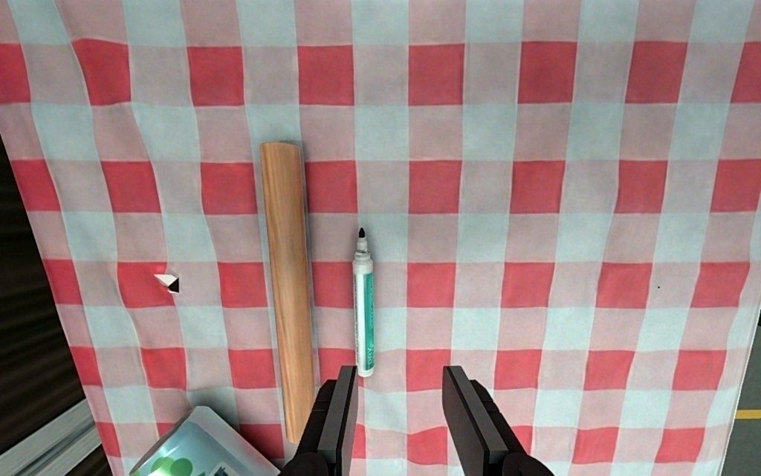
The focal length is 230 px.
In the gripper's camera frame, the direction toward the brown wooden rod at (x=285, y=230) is up.
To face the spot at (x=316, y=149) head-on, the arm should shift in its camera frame up.
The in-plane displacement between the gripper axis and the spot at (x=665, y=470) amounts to twenty-seven centimetres right and eighteen centimetres down.
